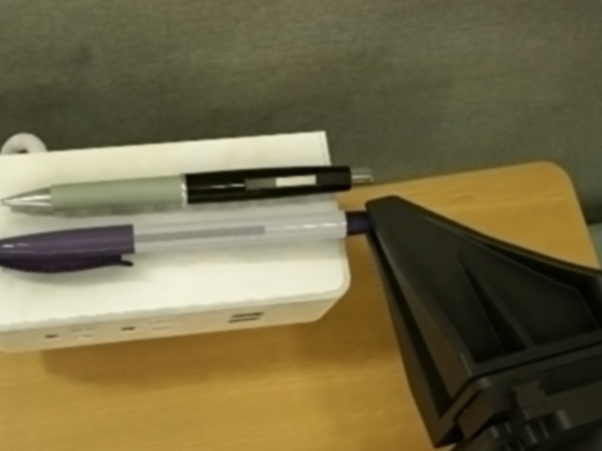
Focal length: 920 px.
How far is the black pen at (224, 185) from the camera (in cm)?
34.7
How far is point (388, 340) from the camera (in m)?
0.43
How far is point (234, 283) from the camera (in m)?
0.34
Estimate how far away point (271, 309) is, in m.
0.35
